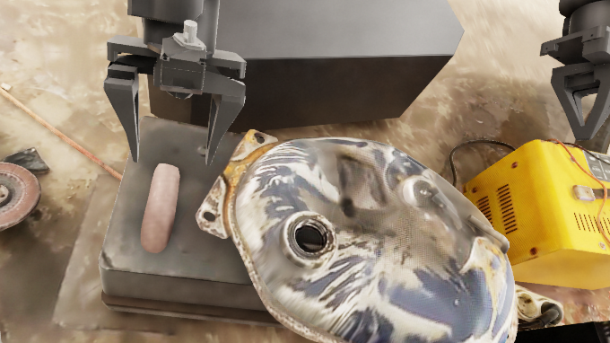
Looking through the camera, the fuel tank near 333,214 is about 457 mm away.
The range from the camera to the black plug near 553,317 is 746 mm.
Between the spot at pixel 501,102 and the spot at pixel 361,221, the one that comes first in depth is the spot at pixel 361,221.
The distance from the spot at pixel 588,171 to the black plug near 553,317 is 286 mm.
